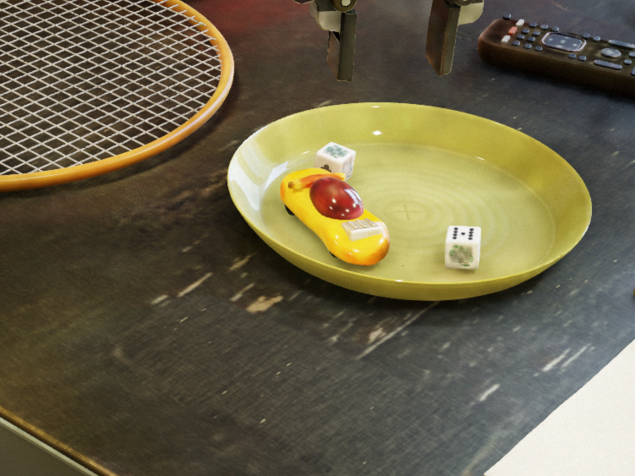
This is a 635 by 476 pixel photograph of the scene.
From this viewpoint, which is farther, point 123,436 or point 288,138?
point 288,138

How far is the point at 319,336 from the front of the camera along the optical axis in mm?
769

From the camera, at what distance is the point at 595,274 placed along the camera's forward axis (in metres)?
0.834

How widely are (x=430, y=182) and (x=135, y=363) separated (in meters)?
0.224

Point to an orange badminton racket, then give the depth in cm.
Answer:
[128,157], 88.0 cm

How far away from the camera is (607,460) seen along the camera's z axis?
2.308 feet

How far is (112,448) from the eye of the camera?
68.8cm

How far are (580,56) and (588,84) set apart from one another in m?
0.018

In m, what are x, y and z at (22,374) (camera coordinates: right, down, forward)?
(-0.127, 0.059, 0.728)

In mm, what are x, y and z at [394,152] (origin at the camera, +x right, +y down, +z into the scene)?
(42, -47, 921)

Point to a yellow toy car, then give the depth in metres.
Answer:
(370,240), 0.815 metres

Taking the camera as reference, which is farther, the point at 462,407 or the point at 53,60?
the point at 53,60

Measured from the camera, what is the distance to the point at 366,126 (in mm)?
927

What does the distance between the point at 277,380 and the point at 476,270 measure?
0.135m

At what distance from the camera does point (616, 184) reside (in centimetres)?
91.7

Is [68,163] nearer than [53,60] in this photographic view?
Yes

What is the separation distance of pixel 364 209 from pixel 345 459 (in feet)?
0.585

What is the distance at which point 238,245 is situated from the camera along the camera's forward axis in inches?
32.77

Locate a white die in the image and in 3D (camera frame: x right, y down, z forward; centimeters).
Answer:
(467, 239), at (7.2, 0.1, 81.2)

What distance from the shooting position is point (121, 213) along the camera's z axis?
0.851 m
